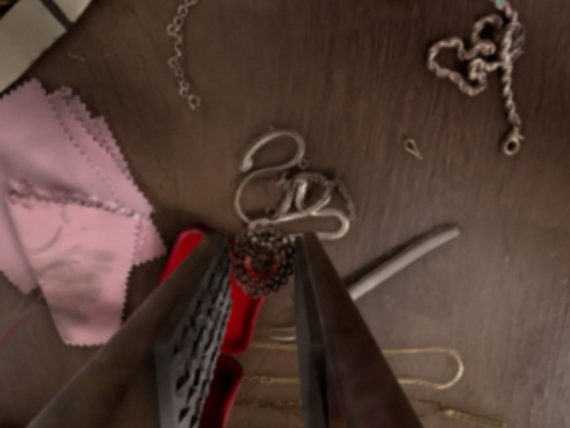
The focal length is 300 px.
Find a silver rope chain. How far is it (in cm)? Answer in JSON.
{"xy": [508, 59], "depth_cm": 13.7}
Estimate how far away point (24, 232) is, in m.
0.15
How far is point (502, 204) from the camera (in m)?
0.16
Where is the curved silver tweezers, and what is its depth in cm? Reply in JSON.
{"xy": [449, 231], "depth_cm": 15.7}
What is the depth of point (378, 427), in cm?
2.9
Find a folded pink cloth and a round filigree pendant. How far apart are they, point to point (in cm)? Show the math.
Folded pink cloth: at (50, 232), depth ≈ 14.7 cm
Round filigree pendant: at (260, 259), depth ≈ 8.9 cm
Offset in the image plane ≈ 10.6 cm
Depth offset = 14.7 - 8.9 = 5.8 cm
Distance = sqrt(offset in the image plane^2 + depth offset^2) = sqrt(10.6^2 + 5.8^2) = 12.1 cm
